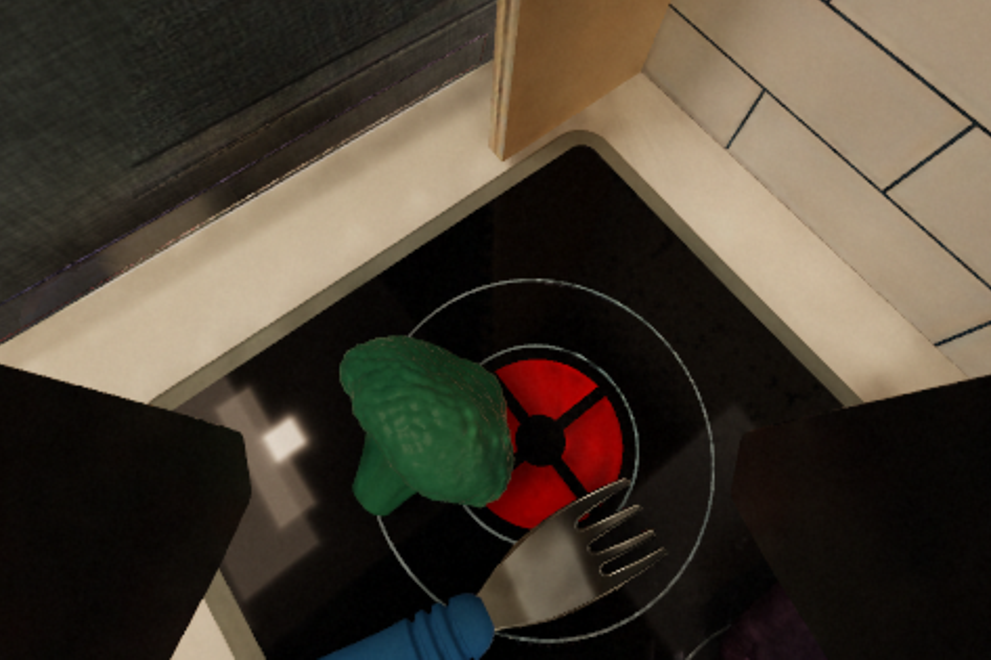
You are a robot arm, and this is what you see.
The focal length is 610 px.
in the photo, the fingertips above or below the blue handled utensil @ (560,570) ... above
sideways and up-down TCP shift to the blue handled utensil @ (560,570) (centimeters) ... 2.3 right, 8.5 down
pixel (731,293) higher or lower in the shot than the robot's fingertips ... higher
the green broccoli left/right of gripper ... left
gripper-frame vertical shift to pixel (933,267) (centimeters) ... 1.1 down
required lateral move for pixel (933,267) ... right
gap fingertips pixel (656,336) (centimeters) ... 12.9
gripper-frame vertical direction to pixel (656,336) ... down
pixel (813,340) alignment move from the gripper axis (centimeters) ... 11.5 right, 4.0 down
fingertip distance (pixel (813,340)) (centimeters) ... 16.6
